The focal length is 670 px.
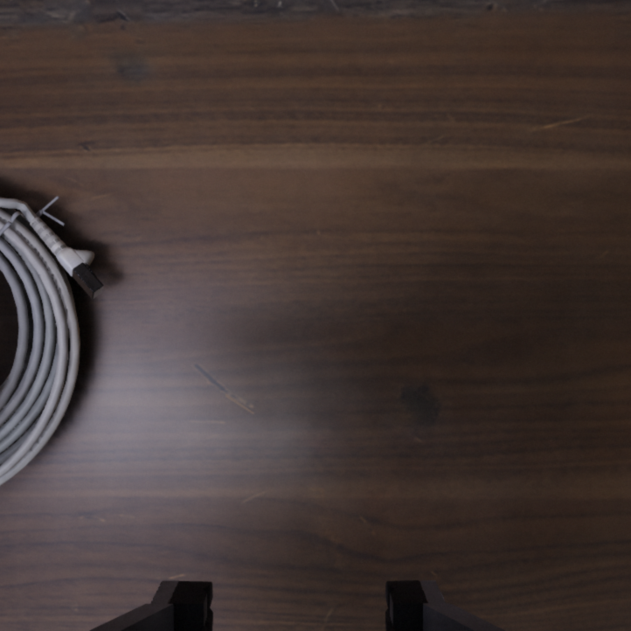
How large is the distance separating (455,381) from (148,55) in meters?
0.235

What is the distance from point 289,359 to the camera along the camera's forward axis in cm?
35.4

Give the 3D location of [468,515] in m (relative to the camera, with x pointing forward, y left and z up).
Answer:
(0.359, -0.082, -0.107)

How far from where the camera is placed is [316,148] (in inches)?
13.74

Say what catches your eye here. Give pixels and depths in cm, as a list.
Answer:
- white ethernet cable [36, 364]: 32.8 cm

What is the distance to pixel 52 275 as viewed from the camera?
12.92 inches

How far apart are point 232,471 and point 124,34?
23.6cm

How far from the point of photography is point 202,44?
34.6cm

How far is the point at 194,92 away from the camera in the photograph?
347mm

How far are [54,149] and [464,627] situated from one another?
11.79 inches

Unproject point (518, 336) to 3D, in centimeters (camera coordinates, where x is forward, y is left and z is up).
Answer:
(35.5, -10.7, -1.1)

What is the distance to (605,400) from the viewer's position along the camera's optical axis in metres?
0.357

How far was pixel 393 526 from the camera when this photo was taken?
359 mm

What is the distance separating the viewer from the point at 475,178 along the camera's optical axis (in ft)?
1.150

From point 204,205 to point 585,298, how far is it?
0.206 m
